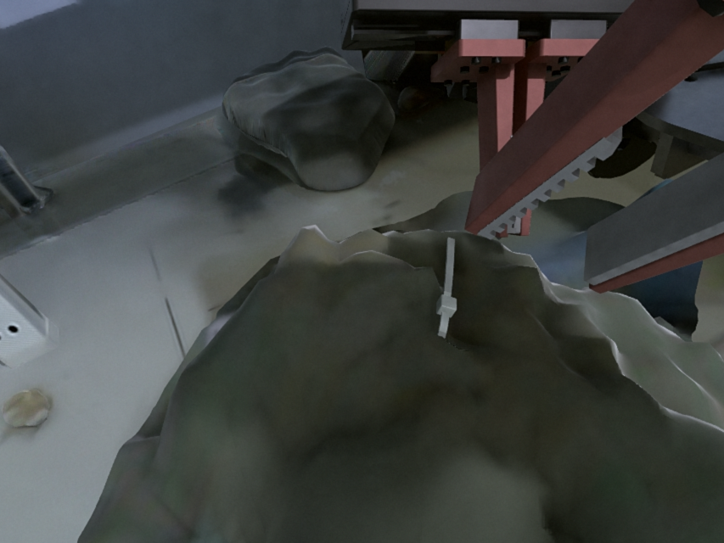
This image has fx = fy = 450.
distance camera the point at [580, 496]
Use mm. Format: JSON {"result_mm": 151}
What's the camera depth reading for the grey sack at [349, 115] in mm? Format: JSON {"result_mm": 610}
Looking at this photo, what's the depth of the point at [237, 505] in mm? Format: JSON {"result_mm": 215}
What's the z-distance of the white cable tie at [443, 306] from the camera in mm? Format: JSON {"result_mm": 168}
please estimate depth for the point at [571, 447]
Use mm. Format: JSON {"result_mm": 148}
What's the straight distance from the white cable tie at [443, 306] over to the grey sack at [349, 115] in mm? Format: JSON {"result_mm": 498}
